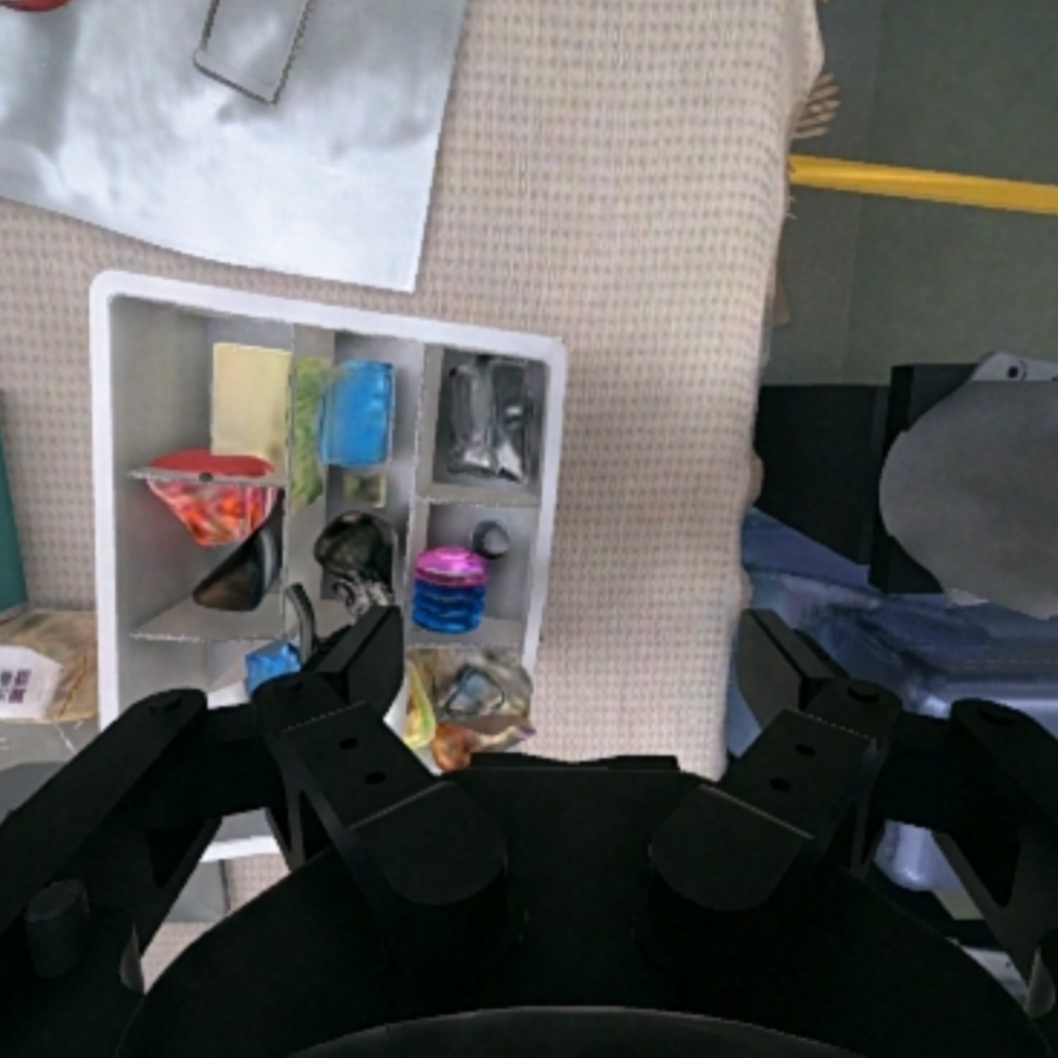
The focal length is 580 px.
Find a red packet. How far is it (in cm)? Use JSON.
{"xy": [200, 505], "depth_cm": 20.4}
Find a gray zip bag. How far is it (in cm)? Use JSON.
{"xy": [122, 119], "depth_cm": 37.4}
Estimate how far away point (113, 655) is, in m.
0.200
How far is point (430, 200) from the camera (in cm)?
39.7
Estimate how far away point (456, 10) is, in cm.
36.9
